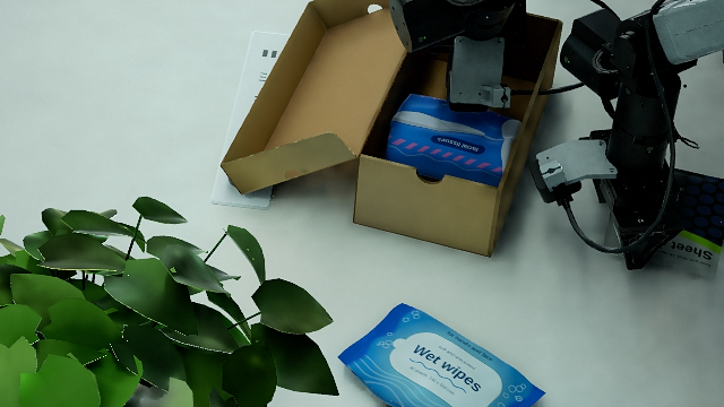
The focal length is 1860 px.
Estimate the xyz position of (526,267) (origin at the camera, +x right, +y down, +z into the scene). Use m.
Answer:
(0.166, 0.064, 1.873)

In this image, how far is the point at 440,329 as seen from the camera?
1.767m

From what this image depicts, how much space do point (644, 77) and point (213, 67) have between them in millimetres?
543

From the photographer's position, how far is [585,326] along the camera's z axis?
1817 millimetres

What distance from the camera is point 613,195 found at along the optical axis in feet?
5.969

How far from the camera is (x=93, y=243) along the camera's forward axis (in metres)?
1.477

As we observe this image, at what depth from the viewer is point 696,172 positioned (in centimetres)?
199.9

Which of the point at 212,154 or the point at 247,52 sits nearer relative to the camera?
the point at 212,154

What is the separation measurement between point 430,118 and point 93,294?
588mm

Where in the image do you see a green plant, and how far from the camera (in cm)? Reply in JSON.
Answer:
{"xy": [175, 362], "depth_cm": 140.2}

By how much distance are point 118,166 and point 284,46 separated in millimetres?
242

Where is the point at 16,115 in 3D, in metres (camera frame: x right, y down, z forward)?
(-0.370, -0.094, 1.994)

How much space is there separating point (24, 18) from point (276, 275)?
49.7 cm

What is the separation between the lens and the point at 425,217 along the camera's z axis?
186.9 cm

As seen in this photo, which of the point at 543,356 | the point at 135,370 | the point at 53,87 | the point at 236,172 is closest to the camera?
the point at 135,370

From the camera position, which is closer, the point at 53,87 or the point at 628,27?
the point at 628,27

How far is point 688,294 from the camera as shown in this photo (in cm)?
186.0

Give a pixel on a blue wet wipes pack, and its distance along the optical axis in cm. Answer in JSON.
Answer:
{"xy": [416, 365], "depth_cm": 173.1}

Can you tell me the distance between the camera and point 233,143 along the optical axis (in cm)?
192.9
